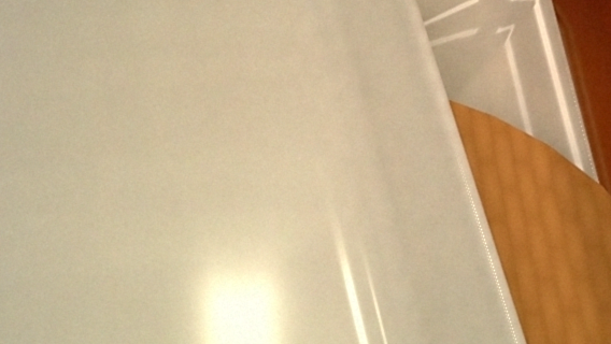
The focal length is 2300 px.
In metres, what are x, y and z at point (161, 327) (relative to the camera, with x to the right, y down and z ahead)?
(-0.024, 0.027, 0.395)

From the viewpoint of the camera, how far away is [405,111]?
1.414ft

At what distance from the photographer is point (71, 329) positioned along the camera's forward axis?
1.297ft

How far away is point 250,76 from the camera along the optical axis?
0.46 meters

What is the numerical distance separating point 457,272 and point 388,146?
0.05 m

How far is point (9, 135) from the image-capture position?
44.5 cm

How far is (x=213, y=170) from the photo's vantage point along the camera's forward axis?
1.425ft

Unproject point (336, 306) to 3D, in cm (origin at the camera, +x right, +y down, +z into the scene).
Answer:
(0.5, 2.3, 39.9)

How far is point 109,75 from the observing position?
1.517 feet

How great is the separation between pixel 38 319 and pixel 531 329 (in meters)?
0.09

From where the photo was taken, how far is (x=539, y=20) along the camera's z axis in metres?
0.49

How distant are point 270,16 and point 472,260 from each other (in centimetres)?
11.2

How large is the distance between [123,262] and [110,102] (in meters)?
0.05

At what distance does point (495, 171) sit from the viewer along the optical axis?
0.44 meters

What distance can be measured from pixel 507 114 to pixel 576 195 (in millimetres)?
40

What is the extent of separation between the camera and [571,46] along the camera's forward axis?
56.9 centimetres

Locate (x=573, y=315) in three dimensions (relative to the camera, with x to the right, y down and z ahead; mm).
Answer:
(47, 25, 403)
